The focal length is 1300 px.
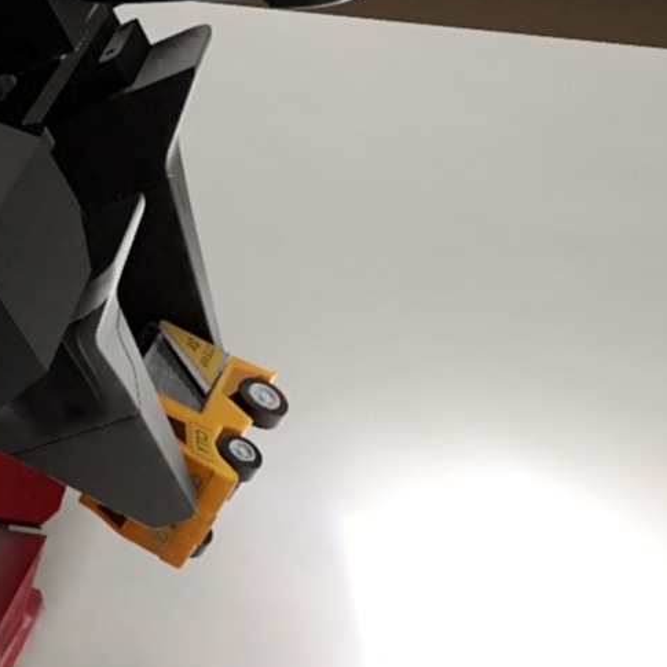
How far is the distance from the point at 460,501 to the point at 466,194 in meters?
0.186

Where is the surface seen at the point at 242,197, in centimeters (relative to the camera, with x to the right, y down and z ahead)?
(-3.4, -5.1, 48.5)

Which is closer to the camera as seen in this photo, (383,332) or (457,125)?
(383,332)

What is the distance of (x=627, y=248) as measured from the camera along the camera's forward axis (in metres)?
0.471

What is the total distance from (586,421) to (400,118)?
0.724 feet

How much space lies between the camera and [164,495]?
25.0 centimetres

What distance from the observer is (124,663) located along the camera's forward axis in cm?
28.5

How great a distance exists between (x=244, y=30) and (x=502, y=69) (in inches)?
5.05

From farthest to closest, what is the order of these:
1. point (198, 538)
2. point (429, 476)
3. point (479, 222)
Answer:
point (479, 222), point (429, 476), point (198, 538)

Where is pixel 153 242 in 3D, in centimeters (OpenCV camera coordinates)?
(-3.9, -2.0, 27.9)

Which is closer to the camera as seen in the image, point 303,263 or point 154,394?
point 154,394

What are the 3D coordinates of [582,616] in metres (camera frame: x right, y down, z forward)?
(0.058, 0.066, 0.309)

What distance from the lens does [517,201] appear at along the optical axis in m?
0.498

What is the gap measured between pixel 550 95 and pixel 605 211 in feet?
0.380

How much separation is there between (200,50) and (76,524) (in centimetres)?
12.5

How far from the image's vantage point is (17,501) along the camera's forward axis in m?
0.306

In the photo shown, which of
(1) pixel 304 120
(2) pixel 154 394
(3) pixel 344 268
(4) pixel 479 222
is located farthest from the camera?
(1) pixel 304 120

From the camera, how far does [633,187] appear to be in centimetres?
51.5

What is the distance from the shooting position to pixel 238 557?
317mm

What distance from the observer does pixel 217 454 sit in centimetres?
25.9

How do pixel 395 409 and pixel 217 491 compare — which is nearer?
pixel 217 491

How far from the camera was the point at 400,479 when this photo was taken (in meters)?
0.348

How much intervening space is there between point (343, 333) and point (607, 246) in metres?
0.118
